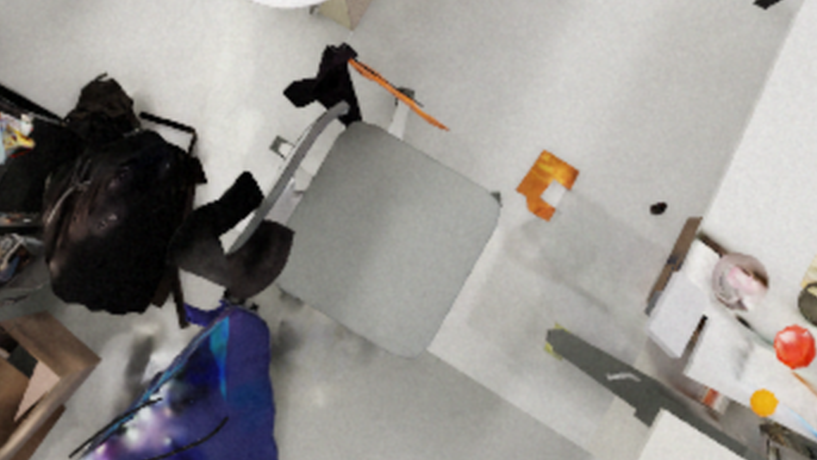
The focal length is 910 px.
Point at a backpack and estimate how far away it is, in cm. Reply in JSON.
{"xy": [127, 177], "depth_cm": 225.7}
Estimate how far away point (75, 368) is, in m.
2.394
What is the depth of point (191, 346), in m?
2.471
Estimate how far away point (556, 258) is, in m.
2.648
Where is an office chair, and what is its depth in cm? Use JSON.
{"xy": [425, 232], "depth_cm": 219.9}
